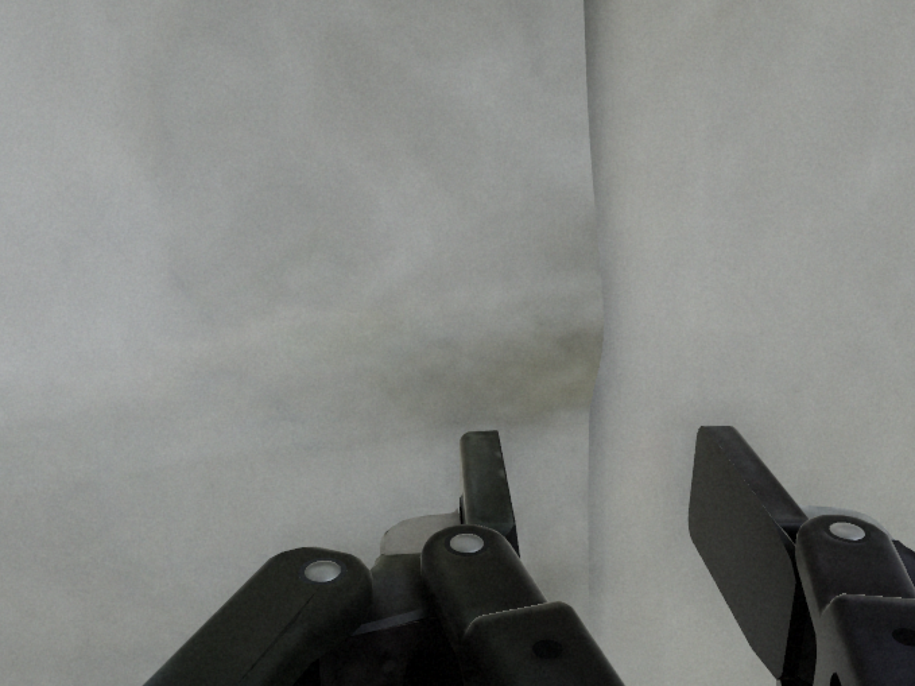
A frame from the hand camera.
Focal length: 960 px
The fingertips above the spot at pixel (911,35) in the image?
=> no
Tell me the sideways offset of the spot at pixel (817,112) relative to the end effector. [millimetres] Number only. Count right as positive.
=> 46
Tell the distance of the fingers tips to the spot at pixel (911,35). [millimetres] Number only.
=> 102
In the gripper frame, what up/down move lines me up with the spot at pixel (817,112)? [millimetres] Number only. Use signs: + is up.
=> 61
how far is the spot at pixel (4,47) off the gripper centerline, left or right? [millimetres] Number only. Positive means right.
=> -102
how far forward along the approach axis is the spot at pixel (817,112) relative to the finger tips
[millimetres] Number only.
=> 29
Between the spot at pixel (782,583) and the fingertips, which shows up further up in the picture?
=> the fingertips
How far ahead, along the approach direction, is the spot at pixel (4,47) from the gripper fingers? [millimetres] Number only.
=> 27
